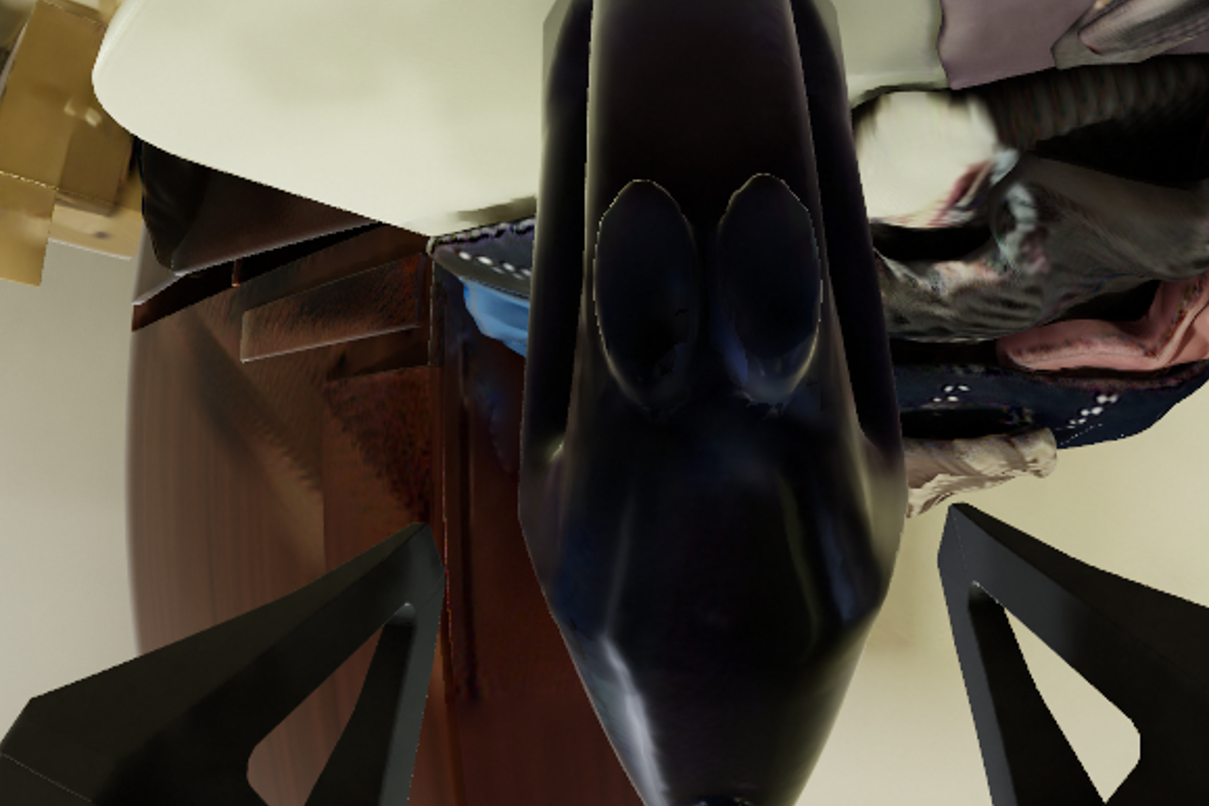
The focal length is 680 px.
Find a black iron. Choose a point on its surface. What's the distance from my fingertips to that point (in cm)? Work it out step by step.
Where the fingertips would meet: at (689, 550), depth ≈ 11.2 cm
Black iron: at (723, 188), depth ≈ 8.4 cm
Ahead = object depth - fingertip depth = 8.4 - 11.2 = -2.8 cm
Right of the fingertips ≈ 0.3 cm
Down from the fingertips ≈ -5.6 cm
Total distance = √(ahead² + right² + down²) = √((-2.8)² + 0.3² + (-5.6)²) = 6.3 cm
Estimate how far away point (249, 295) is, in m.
0.64
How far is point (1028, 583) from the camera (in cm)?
7.8
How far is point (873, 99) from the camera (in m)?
0.25
